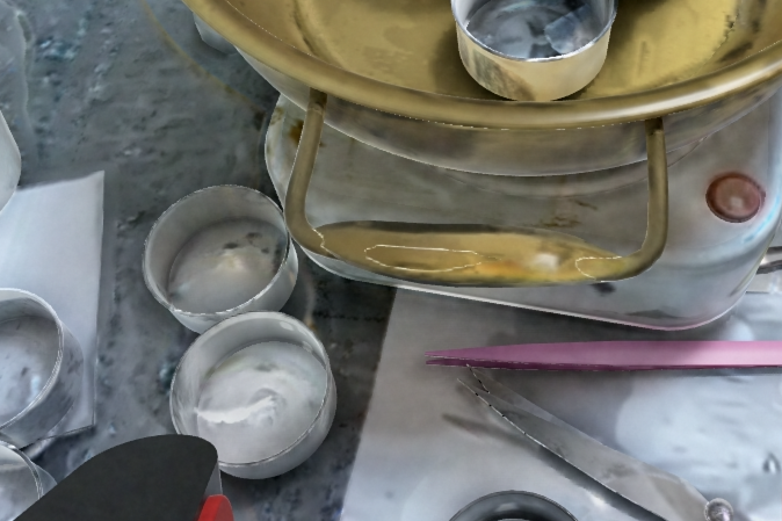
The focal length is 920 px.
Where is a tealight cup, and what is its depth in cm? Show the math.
Location: (241, 366)
Opposite edges: (195, 340), (320, 444)
Apparent span = √((320 - 195)² + (444 - 340)²) = 163 px
Real span ≈ 4.4 cm
Depth = focal length × real span / apparent span = 920 × 4.4 / 163 = 24.8 cm
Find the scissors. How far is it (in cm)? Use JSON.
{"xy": [552, 432], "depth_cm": 24.9}
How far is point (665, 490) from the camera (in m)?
0.241
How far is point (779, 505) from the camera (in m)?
0.245
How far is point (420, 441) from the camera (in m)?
0.254
